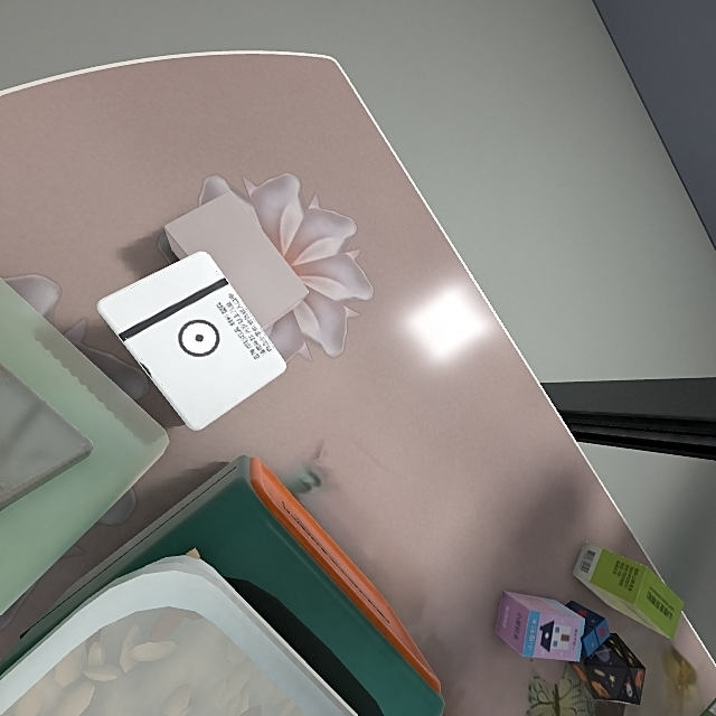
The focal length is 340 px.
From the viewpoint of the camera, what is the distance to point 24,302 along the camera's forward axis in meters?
0.22

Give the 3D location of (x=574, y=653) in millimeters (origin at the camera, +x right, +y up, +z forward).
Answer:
(230, -315, 362)

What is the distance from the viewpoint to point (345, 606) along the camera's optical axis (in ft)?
0.60

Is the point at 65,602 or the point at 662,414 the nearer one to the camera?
the point at 65,602

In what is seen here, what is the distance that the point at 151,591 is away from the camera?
0.09m

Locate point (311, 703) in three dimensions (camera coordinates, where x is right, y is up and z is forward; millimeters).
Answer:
(-14, -102, 101)

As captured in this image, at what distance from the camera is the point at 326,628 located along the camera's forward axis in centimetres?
17.6

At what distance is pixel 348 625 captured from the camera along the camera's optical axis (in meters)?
0.18

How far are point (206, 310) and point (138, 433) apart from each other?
8.3cm

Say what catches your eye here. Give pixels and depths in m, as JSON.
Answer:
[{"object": "black space puzzle", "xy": [604, 675], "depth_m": 0.364}, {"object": "pink blue toy box", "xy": [553, 638], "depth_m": 0.353}, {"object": "white patterned pack", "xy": [161, 308], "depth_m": 0.173}, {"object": "lime green medicine box", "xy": [612, 577], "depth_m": 0.387}]

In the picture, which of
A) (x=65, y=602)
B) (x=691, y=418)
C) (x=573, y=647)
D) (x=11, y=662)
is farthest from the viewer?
(x=691, y=418)

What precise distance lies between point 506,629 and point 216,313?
1.403 ft

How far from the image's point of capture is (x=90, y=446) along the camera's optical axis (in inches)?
5.22

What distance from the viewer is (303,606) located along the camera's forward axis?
0.17 metres

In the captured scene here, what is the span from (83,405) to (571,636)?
494 millimetres

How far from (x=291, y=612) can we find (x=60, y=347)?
0.665ft

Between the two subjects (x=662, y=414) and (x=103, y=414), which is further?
(x=662, y=414)

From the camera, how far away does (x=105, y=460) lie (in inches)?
5.65
